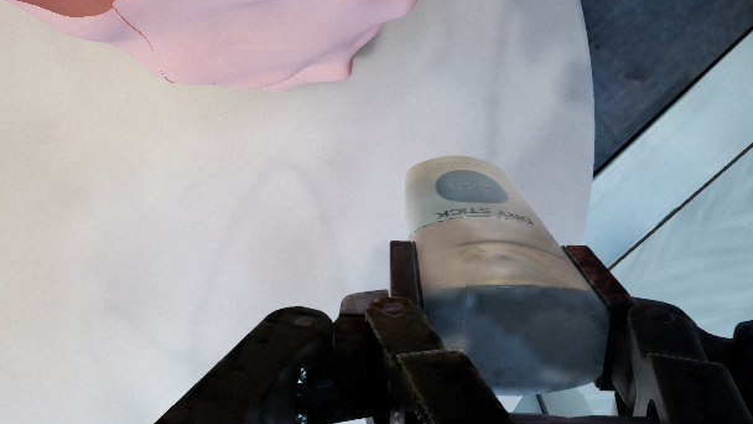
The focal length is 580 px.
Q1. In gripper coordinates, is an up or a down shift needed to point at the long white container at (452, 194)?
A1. Up

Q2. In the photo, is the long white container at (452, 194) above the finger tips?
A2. Yes

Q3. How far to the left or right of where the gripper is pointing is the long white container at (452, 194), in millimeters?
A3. Left 6 mm

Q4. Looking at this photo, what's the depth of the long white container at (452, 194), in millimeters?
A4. Around 193 mm

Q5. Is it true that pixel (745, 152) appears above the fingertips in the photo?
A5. Yes

